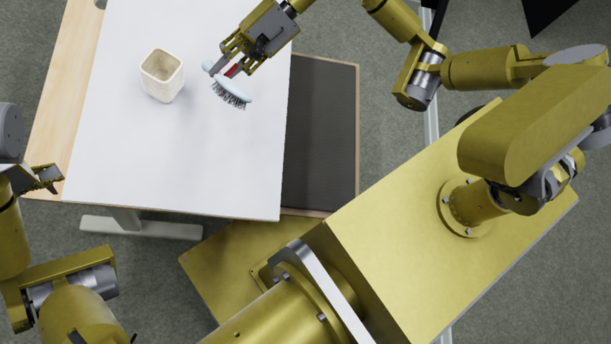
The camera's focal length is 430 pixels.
Q: The beige square cup width? Measure in centimeters.
A: 12.0 centimetres
Q: Identify whichever of the light blue hairbrush at (233,90) and the beige square cup lies farther from the camera.
A: the beige square cup
